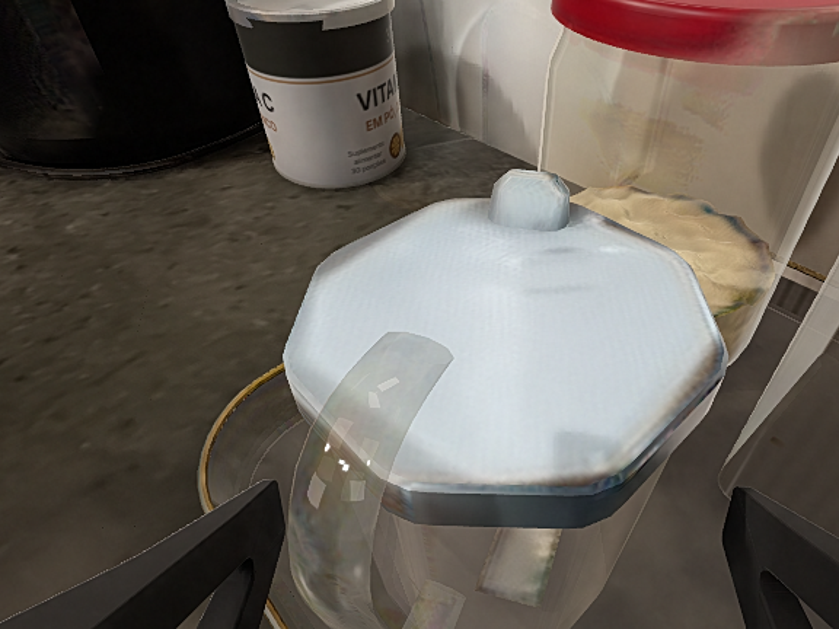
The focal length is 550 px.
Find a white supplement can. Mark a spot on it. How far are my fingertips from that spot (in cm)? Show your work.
Where the fingertips would meet: pixel (499, 509), depth ≈ 11.0 cm
White supplement can: pixel (351, 109), depth ≈ 32.9 cm
Ahead = object depth − fingertip depth = 32.9 − 11.0 = 21.9 cm
Right of the fingertips ≈ -7.7 cm
Down from the fingertips ≈ -16.1 cm
Total distance = √(ahead² + right² + down²) = √(21.9² + (-7.7)² + (-16.1)²) = 28.3 cm
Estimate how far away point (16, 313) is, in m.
0.274
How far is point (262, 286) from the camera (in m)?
0.288
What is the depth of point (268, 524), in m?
0.106
